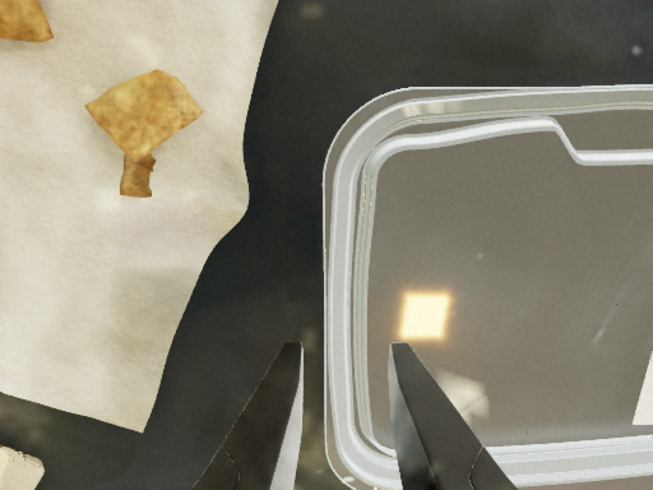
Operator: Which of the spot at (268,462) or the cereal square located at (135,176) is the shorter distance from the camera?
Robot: spot at (268,462)
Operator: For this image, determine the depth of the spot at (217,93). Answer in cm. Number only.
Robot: 12.7
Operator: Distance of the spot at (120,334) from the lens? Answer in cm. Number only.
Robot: 14.4
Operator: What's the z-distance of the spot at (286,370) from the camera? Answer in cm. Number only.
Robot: 11.6
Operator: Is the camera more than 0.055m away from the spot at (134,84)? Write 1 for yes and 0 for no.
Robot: 1
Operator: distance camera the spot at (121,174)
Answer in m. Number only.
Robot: 0.132
